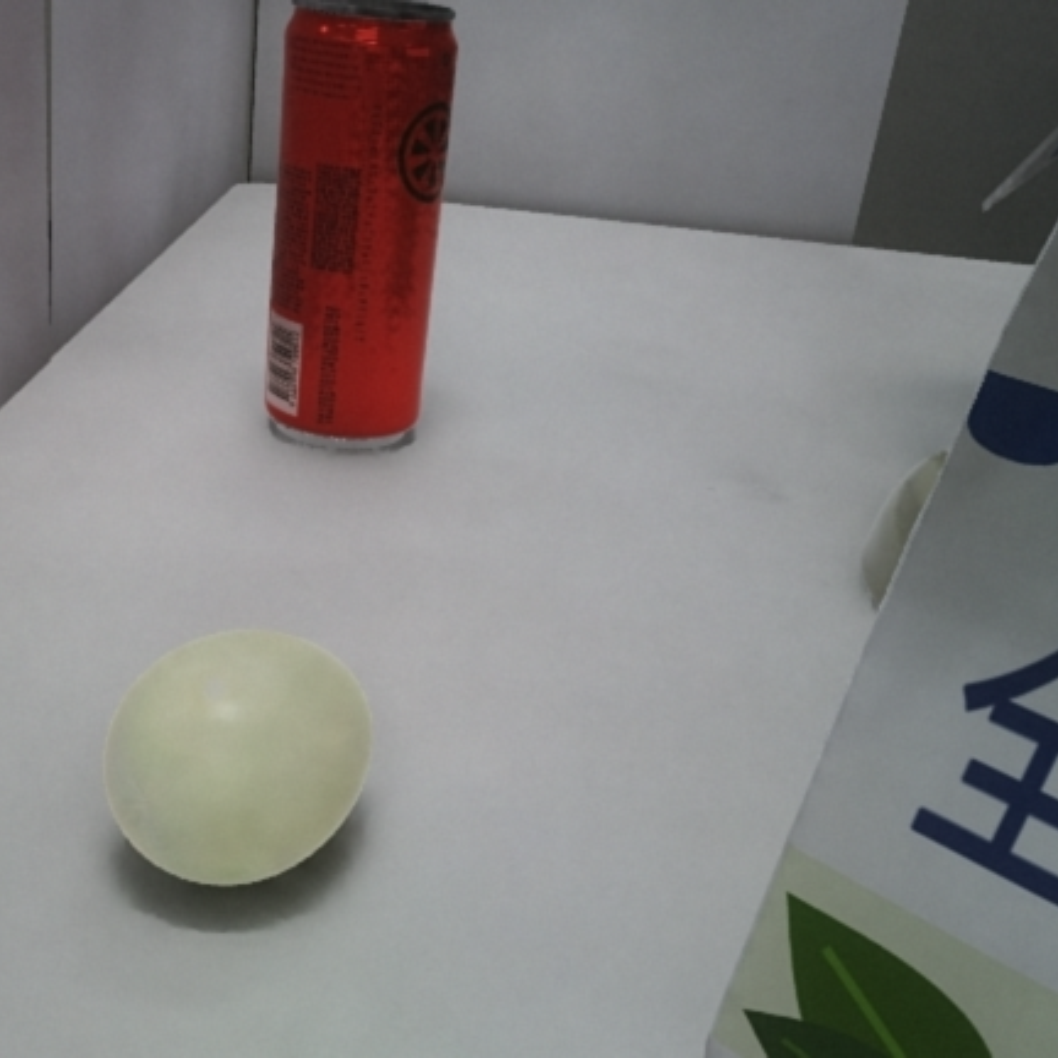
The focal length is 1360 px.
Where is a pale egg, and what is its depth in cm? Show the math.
Location: (243, 772)
Edges: (103, 756), (372, 756)
Size in the image = 372 − 103 = 269 px
Real size ≈ 5.1 cm
Distance from the camera = focal length × real size ÷ size in the image = 1360 × 5.1 ÷ 269 = 25.8 cm
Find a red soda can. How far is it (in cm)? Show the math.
Location: (344, 111)
Edges: (274, 218), (438, 228)
Size in the image = √((438 − 274)² + (228 − 218)²) = 164 px
Real size ≈ 5.6 cm
Distance from the camera = focal length × real size ÷ size in the image = 1360 × 5.6 ÷ 164 = 46.4 cm
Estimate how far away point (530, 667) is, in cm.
35.6
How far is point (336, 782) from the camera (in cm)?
25.4
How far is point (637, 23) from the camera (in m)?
0.85
